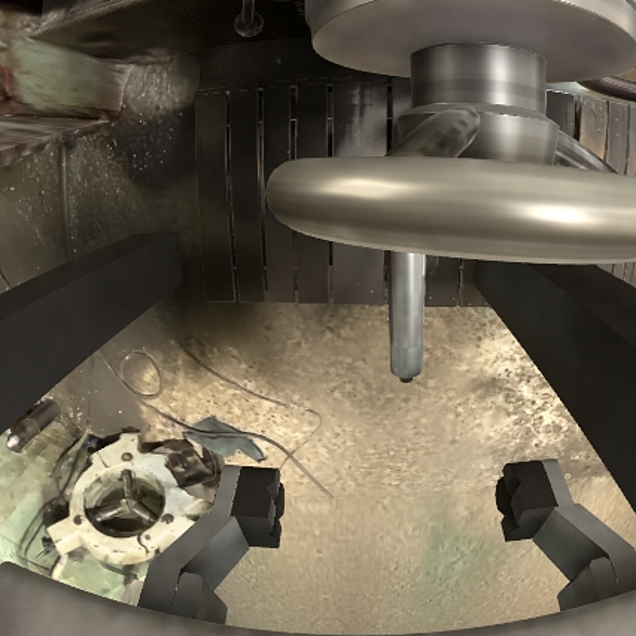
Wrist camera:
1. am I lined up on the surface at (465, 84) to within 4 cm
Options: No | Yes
No
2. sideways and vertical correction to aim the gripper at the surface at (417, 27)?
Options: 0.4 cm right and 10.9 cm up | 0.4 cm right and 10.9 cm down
0.4 cm right and 10.9 cm up
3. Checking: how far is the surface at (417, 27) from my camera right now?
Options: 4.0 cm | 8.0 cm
8.0 cm
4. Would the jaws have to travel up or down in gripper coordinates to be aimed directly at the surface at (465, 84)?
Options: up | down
up
